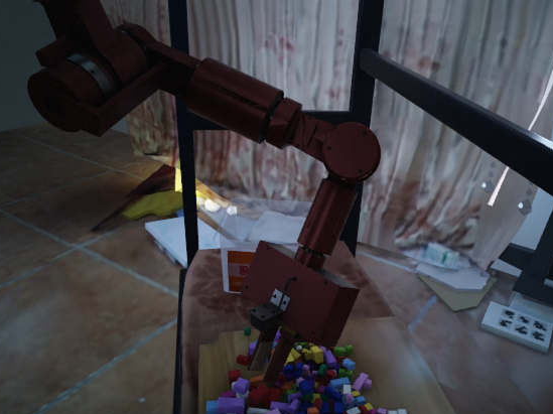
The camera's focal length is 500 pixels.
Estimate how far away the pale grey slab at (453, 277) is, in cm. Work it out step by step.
True span ≈ 23.4 cm
Endpoints: (419, 273), (486, 282)
Apparent span = √((486 − 419)² + (282 − 273)²) = 68 px
Distance from the camera = focal length × true span ÷ apparent span = 500 × 23.4 ÷ 68 = 172.1 cm
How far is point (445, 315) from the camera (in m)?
1.633
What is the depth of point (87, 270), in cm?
177.9
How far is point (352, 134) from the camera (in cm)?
52.2
